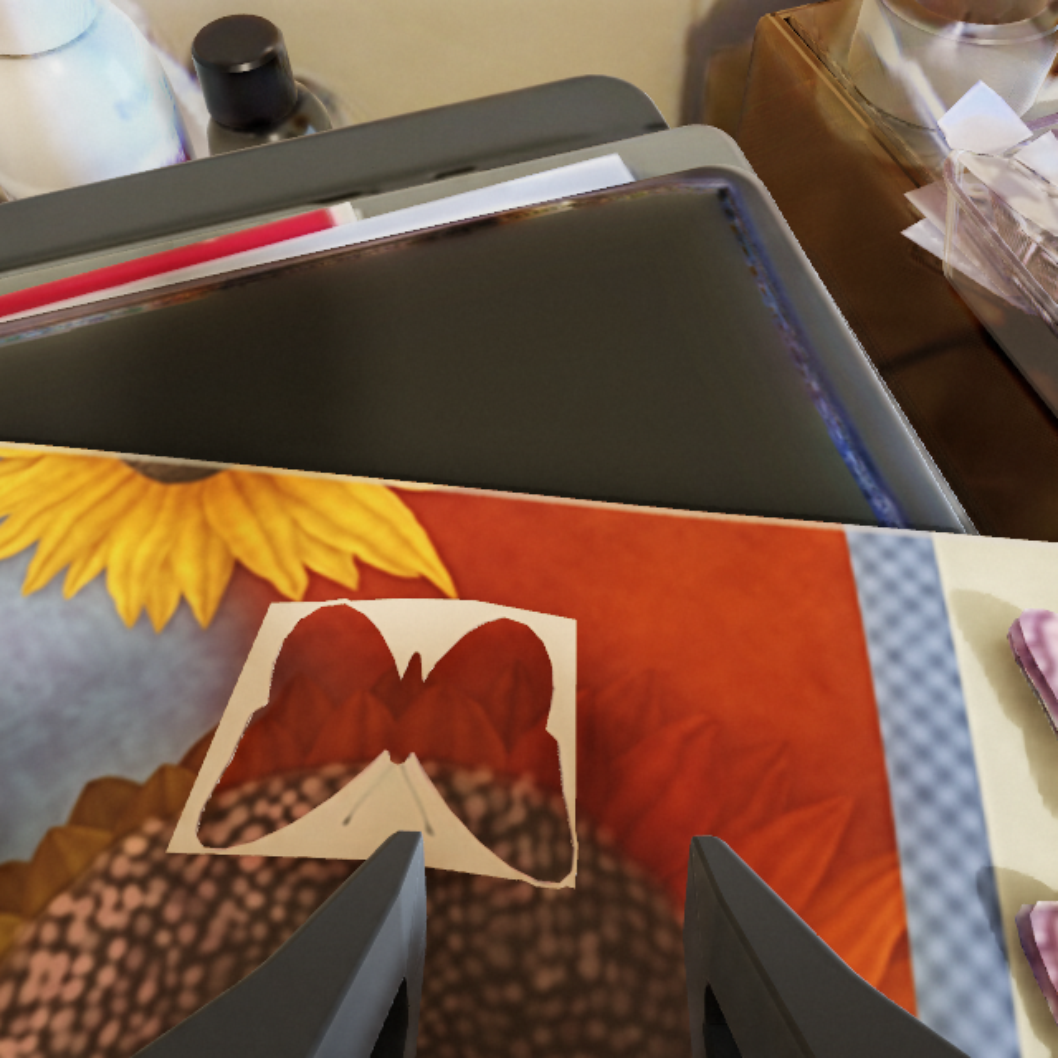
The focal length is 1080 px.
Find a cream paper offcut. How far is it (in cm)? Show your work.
Position in the image: (344, 835)
Edges: (223, 717), (574, 750)
Size in the image = √((574 − 223)² + (750 − 717)²) = 353 px
Real size ≈ 5.5 cm
Depth = focal length × real size / size in the image = 1080 × 5.5 / 353 = 16.8 cm
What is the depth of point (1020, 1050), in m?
0.15
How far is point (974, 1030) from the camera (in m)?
0.15
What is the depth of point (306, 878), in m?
0.16
